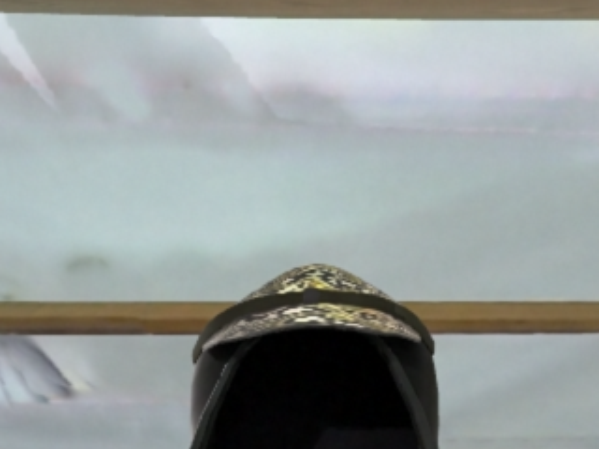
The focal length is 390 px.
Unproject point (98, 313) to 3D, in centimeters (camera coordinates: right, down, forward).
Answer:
(-17.8, 8.9, 35.6)

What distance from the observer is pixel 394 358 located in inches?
4.05

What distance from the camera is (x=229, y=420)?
5.41 inches

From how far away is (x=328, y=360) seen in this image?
0.539 feet

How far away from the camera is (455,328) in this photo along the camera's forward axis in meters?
0.337

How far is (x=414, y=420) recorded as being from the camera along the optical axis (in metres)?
0.088

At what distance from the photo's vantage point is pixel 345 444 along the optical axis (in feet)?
0.402

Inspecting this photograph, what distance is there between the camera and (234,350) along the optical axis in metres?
0.111

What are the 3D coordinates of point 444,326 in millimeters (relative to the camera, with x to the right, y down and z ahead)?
(137, 101, 337)

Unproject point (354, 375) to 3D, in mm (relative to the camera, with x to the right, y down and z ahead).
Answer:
(25, 67, 154)

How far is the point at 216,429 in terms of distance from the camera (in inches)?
5.27

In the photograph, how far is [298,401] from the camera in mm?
143
